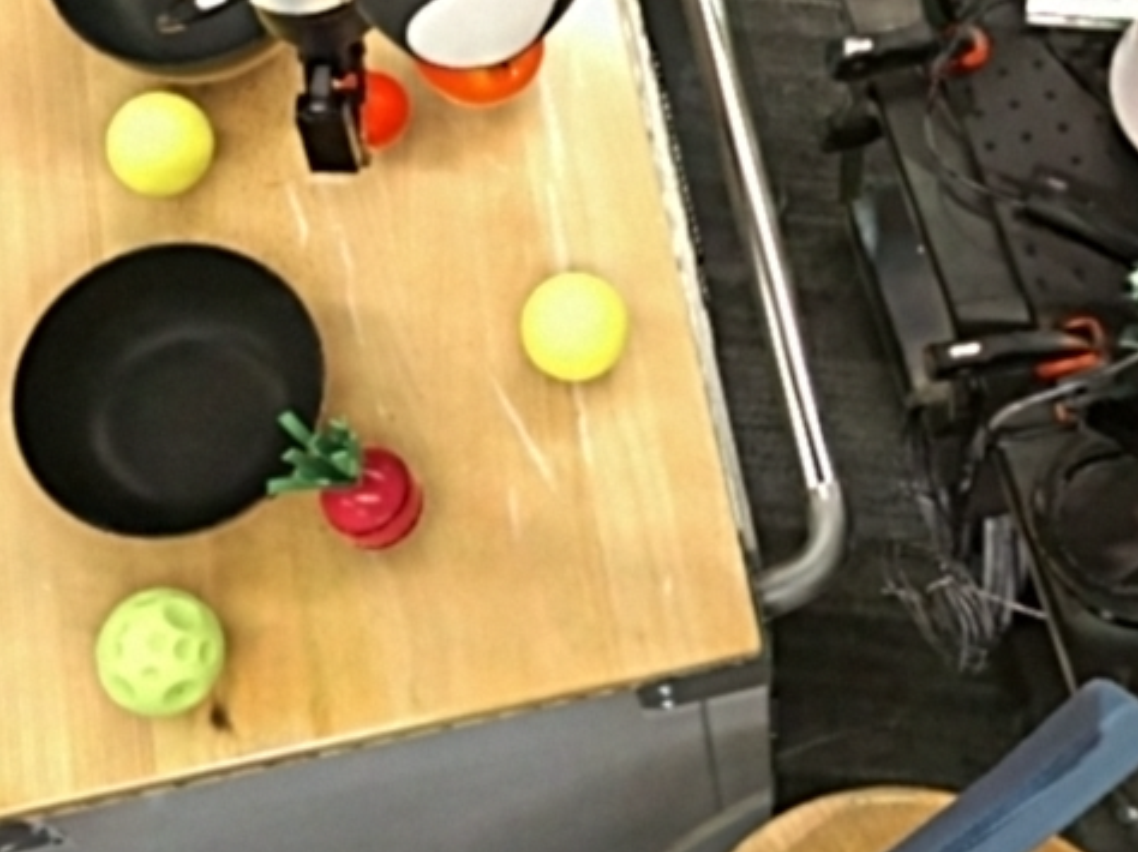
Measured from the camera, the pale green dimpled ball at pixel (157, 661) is 1.21 metres away.
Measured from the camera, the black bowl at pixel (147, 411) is 1.34 metres away.
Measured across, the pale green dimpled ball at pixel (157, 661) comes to 0.06 metres.
